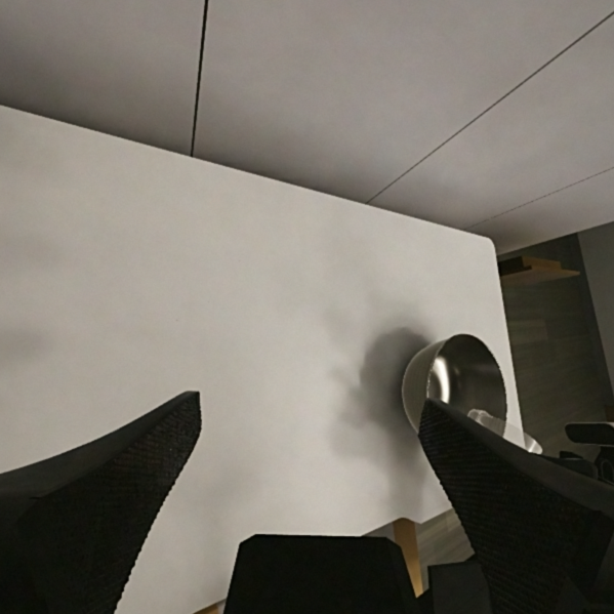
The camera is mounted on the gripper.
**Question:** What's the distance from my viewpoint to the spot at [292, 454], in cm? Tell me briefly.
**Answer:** It's about 38.4 cm away.

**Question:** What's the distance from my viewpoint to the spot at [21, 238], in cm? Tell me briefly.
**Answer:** It's about 28.7 cm away.

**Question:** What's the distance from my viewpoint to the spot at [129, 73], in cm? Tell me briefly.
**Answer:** It's about 33.2 cm away.

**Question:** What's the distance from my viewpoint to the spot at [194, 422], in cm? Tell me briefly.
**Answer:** It's about 11.4 cm away.

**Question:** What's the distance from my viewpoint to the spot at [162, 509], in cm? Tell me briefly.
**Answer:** It's about 30.6 cm away.

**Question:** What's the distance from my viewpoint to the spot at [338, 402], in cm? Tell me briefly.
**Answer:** It's about 43.1 cm away.

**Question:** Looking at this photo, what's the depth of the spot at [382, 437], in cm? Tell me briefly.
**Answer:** Approximately 46.0 cm.

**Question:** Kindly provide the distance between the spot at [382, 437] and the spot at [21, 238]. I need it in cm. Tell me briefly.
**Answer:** They're about 56.5 cm apart.

